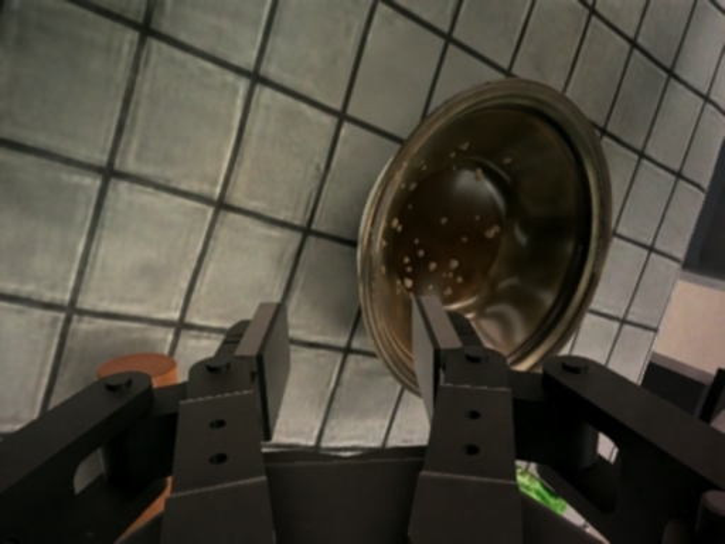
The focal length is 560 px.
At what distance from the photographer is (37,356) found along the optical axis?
185 mm

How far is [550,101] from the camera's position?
0.709ft

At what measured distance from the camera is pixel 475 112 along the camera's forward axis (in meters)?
0.21

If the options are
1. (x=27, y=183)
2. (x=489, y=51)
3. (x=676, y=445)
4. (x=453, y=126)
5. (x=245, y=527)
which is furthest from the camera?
(x=489, y=51)

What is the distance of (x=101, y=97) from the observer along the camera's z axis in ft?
0.58

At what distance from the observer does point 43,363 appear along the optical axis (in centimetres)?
18.6

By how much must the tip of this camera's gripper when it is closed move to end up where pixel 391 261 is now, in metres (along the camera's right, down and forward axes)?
(0.016, -0.023, 0.083)

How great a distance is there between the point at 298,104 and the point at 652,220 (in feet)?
0.79

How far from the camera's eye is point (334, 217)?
0.23 meters

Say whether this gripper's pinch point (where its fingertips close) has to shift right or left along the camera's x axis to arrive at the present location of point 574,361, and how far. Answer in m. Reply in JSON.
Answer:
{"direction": "right", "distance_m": 0.045}

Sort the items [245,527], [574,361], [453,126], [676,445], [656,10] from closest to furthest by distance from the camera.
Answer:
[245,527] → [676,445] → [574,361] → [453,126] → [656,10]

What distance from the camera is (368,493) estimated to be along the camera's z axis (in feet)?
0.26

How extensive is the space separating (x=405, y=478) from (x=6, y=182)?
6.06 inches

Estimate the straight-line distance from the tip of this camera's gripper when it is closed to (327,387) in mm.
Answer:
100

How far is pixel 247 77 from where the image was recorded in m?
0.20

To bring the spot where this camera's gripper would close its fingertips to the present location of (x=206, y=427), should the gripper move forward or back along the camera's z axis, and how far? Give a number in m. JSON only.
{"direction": "back", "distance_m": 0.070}

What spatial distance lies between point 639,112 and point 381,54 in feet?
0.56

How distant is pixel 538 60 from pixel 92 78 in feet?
0.64

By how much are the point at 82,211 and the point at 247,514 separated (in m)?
0.15

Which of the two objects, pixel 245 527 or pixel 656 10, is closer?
pixel 245 527

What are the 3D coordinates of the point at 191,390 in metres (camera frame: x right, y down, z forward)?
(-0.032, 0.022, 0.106)

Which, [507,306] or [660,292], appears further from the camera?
[660,292]

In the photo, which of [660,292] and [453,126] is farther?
[660,292]

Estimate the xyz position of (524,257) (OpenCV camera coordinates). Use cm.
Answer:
(7.8, -0.7, 26.9)

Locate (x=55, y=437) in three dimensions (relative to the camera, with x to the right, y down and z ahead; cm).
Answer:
(-5.1, 2.7, 9.2)

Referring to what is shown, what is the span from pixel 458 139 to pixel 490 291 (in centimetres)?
7.9

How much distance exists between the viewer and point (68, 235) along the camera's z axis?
179mm
